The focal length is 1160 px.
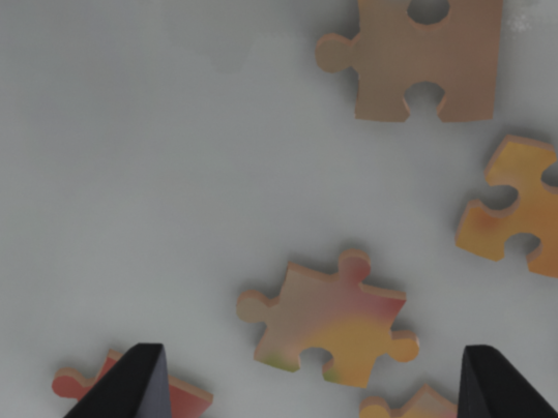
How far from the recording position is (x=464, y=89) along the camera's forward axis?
0.470 ft

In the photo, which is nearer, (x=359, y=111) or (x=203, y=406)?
(x=359, y=111)

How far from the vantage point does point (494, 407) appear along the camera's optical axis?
9.7 cm

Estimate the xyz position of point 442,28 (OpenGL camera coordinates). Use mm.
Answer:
(20, 22, -139)

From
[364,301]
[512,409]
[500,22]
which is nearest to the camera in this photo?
[512,409]

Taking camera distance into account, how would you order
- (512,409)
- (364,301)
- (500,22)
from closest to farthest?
(512,409), (500,22), (364,301)

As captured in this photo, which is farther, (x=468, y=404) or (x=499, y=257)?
(x=499, y=257)

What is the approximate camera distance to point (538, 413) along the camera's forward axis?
9.6cm

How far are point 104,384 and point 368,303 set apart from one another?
0.07 metres

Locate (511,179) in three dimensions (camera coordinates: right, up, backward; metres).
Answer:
(0.030, 0.004, -0.150)

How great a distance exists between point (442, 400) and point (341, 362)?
0.02 metres

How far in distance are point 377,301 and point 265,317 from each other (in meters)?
0.02

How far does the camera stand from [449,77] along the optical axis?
142 millimetres

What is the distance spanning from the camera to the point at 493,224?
0.15 m

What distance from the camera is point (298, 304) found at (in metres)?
0.16

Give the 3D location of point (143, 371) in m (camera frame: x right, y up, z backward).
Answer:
(-0.012, -0.015, -0.106)

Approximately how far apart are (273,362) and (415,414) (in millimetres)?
23

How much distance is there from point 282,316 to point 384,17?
48 mm

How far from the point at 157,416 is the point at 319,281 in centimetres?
5.4

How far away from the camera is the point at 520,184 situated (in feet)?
0.49

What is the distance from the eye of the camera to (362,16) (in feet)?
0.45

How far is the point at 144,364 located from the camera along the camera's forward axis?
108 mm
